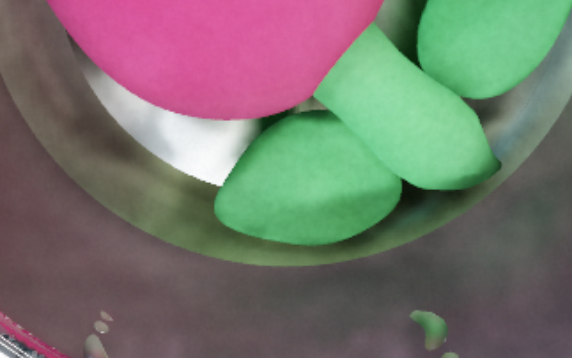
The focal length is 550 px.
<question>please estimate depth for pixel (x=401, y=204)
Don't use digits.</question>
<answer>one hundred twenty-one millimetres</answer>
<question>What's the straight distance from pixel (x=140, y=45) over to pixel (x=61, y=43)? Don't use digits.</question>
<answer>thirty-eight millimetres</answer>
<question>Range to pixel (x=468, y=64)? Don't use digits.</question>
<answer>one hundred four millimetres</answer>
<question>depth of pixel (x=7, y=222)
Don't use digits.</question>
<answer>seventy-eight millimetres</answer>
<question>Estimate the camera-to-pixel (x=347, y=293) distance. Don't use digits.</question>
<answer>one hundred three millimetres</answer>
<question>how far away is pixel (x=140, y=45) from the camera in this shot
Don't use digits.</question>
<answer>eighty millimetres</answer>
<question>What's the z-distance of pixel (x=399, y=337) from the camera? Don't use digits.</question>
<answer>eighty-eight millimetres</answer>
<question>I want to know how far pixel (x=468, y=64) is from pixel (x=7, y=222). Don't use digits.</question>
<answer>eighty-four millimetres</answer>
